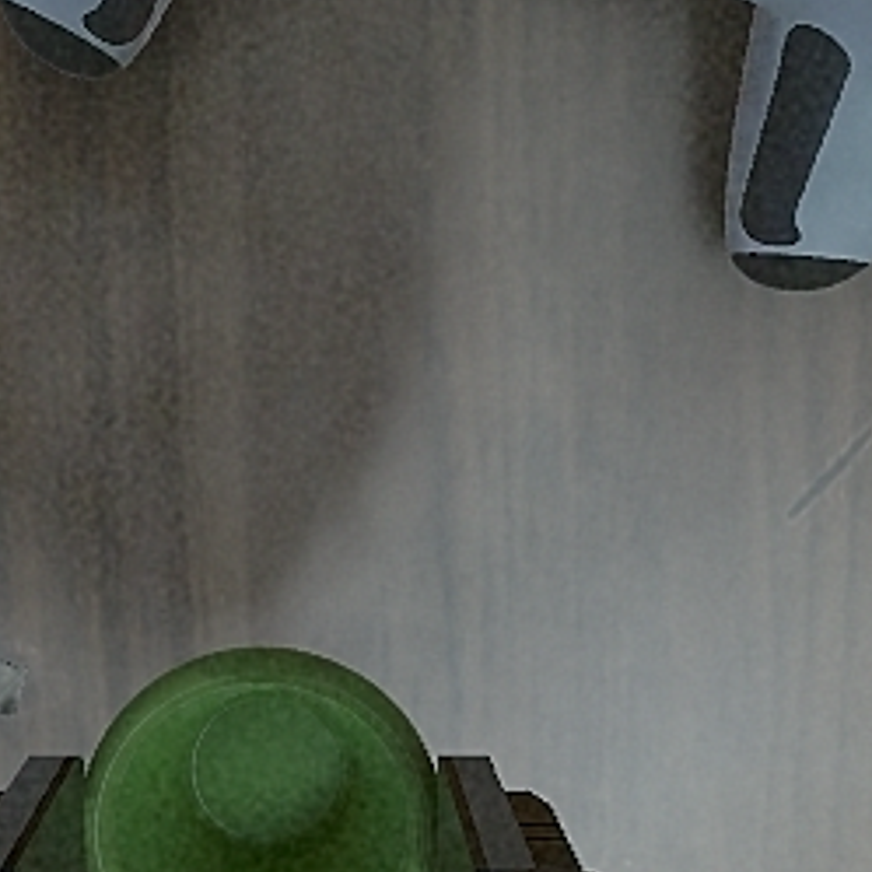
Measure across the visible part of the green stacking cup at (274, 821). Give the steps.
Real size ≈ 4.8 cm
Edges: (84, 821), (437, 821)
Size in pixels = 437 − 84 = 353 px
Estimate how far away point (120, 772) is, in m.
0.16
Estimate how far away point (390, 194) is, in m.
0.21
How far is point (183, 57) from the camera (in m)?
0.21
